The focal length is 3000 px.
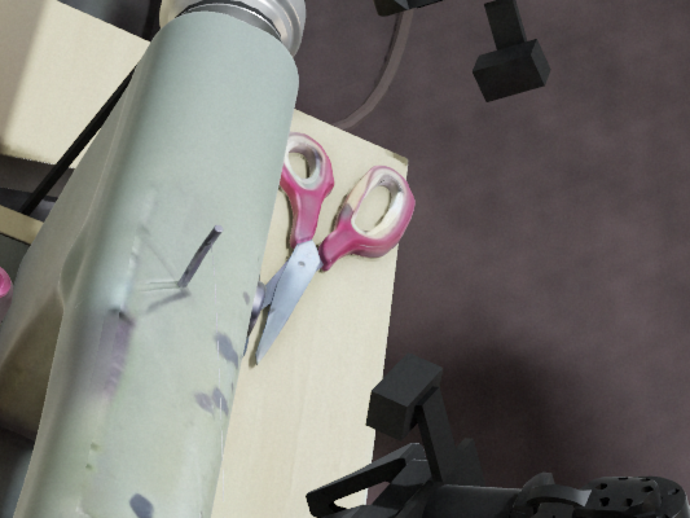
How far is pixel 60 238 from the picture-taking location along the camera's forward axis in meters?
1.70

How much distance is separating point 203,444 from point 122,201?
6.39 inches

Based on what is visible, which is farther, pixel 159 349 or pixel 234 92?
pixel 234 92

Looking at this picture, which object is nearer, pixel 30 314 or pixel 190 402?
pixel 190 402

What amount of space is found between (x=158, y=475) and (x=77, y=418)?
5.2 centimetres

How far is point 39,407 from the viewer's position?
1694mm

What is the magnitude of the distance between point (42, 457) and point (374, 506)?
0.24 meters

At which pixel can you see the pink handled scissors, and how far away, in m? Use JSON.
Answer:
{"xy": [399, 216], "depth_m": 1.965}

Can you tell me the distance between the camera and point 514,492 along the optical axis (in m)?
1.62

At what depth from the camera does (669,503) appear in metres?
1.57

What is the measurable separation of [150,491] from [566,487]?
25.6 cm

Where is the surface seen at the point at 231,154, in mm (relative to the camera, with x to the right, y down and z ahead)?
(-61, -56, 1608)

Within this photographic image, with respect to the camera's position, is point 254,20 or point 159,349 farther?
point 254,20

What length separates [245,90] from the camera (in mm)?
1646

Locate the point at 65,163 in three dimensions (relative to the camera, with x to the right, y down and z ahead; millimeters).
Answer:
(-168, -57, 1807)

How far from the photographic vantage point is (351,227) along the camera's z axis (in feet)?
6.36

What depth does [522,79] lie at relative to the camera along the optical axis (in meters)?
1.94

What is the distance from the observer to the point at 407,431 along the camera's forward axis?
5.296 feet
